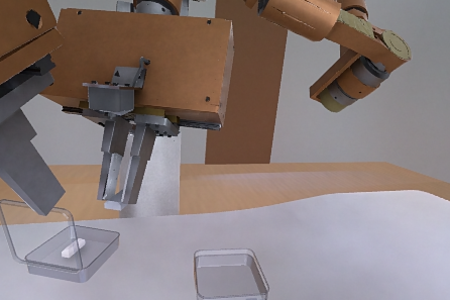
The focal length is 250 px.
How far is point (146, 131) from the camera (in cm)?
21.5
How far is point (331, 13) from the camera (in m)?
0.325
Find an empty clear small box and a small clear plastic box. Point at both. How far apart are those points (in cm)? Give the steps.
Empty clear small box: pixel (245, 290), depth ≈ 18.8 cm
Small clear plastic box: pixel (58, 230), depth ≈ 17.7 cm
Gap across the image ≈ 14.0 cm
Depth gap = 18.8 - 17.7 = 1.1 cm
Straight-line distance = √(gap across the image² + depth gap²) = √(14.0² + 1.1²) = 14.0 cm
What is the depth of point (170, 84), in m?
0.207
